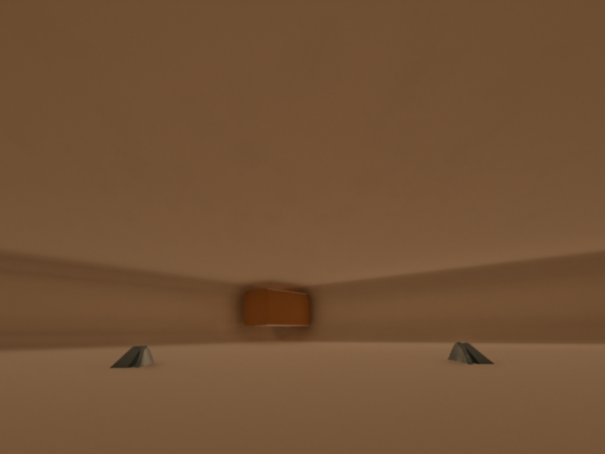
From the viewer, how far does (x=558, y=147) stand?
0.344 feet

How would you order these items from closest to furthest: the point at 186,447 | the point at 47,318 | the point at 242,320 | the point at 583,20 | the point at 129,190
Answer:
the point at 186,447 < the point at 583,20 < the point at 129,190 < the point at 47,318 < the point at 242,320

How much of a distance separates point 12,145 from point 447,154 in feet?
0.416

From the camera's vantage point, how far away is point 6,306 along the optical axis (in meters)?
0.216

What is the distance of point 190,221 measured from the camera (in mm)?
162

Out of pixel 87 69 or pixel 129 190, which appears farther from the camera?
pixel 129 190

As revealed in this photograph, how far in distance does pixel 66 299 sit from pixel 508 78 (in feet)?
0.941

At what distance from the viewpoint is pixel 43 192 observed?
0.409 ft

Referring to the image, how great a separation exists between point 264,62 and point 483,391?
0.068m

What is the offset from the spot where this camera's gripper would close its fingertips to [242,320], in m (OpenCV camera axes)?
(-0.066, 0.059, 0.266)

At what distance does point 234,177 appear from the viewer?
117mm

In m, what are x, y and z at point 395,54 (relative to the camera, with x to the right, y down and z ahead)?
(0.018, -0.034, 0.068)

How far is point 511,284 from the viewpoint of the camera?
0.926ft

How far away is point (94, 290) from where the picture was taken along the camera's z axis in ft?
0.851

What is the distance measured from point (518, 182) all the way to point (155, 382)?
0.434 ft

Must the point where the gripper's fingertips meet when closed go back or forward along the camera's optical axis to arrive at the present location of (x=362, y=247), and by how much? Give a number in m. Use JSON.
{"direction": "forward", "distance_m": 0.110}

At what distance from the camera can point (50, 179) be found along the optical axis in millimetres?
114

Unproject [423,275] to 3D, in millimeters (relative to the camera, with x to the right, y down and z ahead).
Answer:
(109, 44, 316)

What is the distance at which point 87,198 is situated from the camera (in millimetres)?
131

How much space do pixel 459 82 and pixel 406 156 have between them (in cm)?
3.2

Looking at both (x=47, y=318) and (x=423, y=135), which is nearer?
(x=423, y=135)

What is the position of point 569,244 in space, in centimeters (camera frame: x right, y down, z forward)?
(16.6, 1.1, 22.2)

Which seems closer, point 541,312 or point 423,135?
point 423,135

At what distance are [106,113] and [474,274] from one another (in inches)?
11.63

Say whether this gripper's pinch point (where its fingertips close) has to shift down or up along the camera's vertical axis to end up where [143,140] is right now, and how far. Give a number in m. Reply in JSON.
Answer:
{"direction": "up", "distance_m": 0.067}

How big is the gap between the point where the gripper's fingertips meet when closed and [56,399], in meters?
0.073

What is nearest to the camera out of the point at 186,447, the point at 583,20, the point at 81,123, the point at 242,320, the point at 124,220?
the point at 186,447
